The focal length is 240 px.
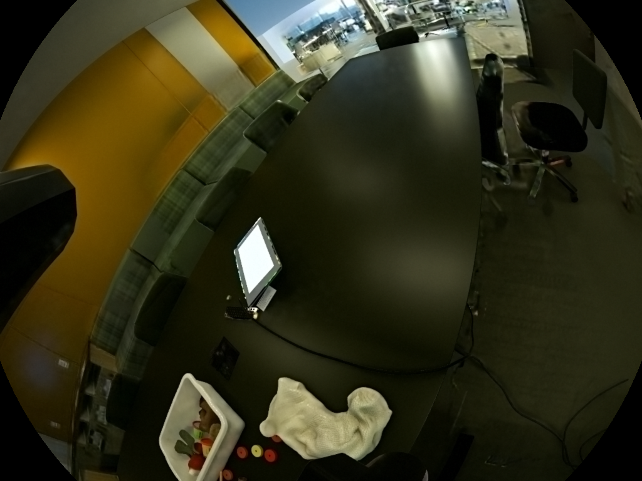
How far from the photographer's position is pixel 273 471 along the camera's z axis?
1.266ft

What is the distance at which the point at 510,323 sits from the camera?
0.836m

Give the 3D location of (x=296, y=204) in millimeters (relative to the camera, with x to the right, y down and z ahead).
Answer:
(-96, -144, 932)

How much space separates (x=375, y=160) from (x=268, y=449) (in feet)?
3.237

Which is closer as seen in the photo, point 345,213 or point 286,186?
point 345,213

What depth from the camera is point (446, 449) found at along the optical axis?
2.184 feet

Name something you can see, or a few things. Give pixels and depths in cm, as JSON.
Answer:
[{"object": "white towel", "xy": [297, 417], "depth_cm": 42.3}, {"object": "chair", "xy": [534, 129], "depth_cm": 78.0}, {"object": "black cable", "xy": [410, 372], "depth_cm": 39.0}, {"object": "tablet", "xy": [257, 247], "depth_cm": 78.9}]

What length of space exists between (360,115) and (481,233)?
958 millimetres

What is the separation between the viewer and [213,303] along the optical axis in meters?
0.873

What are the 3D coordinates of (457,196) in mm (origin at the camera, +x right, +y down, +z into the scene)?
(379, -122, 570)

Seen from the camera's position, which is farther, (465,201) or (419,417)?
(465,201)

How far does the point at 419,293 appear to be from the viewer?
0.497 m

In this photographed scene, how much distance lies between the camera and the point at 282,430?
40.4 cm

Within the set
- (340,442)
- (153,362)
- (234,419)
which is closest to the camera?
(340,442)

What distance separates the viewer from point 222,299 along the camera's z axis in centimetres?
85.7

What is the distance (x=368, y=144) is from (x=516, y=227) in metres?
1.006

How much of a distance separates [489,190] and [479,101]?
2.141 feet

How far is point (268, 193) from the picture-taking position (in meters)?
1.117
